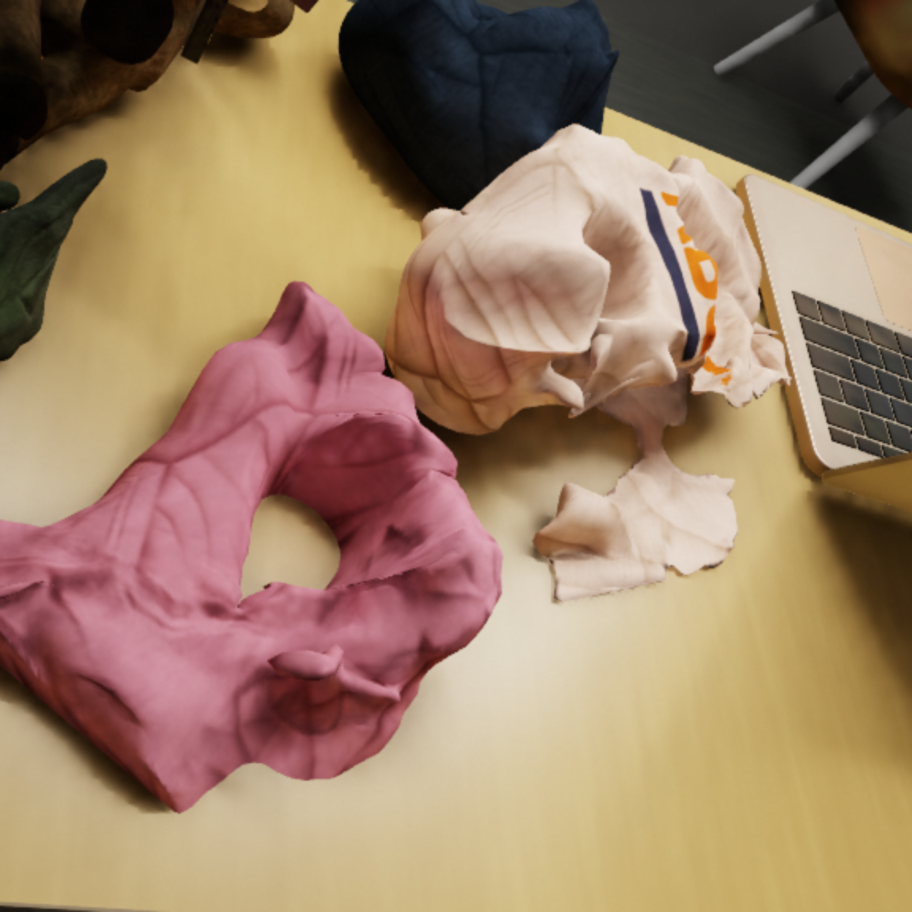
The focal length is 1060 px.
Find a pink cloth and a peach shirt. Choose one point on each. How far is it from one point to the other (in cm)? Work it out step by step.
Pink cloth: at (76, 613), depth: about 31.3 cm
Peach shirt: at (580, 288), depth: about 38.4 cm
Offset across the image: about 19.7 cm
Depth offset = 38.4 - 31.3 = 7.1 cm
Total distance = sqrt(offset across the image^2 + depth offset^2) = sqrt(19.7^2 + 7.1^2) = 20.9 cm
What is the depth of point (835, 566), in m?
0.521
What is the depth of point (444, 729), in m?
0.381
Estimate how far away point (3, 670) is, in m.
0.324
